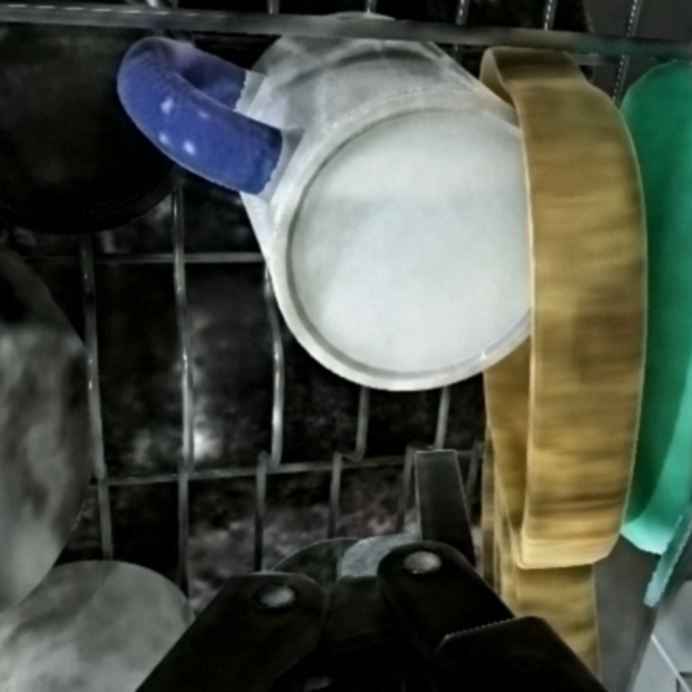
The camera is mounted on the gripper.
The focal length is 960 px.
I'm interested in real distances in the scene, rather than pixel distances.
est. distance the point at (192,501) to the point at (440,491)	32 centimetres.
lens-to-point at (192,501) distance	45 centimetres.
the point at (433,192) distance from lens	24 centimetres.
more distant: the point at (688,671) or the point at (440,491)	The point at (688,671).
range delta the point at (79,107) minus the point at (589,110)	9 centimetres.
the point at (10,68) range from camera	29 centimetres.
